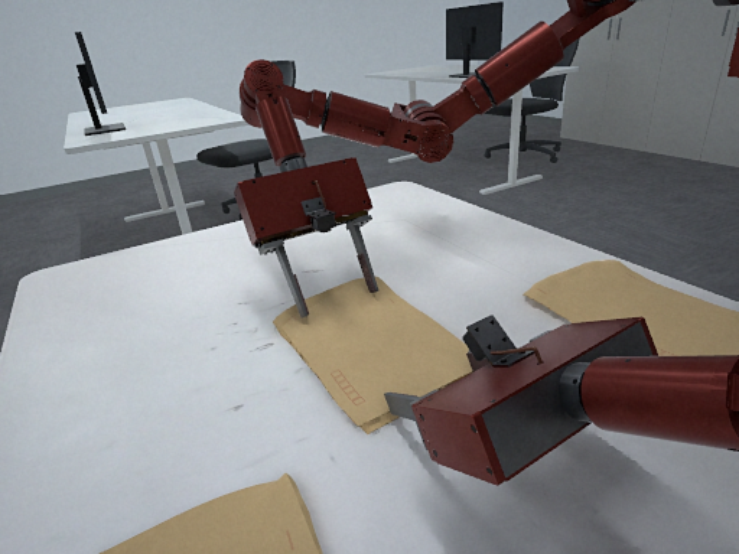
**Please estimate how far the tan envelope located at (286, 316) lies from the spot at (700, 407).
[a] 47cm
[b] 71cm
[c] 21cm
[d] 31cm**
a

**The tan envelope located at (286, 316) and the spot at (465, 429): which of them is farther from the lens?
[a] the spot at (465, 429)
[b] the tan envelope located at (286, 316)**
b

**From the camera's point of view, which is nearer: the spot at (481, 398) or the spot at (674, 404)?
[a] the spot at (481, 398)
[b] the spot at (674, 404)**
b

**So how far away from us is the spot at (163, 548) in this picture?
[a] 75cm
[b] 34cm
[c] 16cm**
b

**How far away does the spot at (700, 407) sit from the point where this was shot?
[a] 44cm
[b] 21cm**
b

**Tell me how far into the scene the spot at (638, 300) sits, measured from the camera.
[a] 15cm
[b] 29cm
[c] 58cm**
c

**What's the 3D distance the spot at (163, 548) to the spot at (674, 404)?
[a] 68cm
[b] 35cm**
b

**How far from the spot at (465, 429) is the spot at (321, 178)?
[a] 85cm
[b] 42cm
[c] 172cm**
b

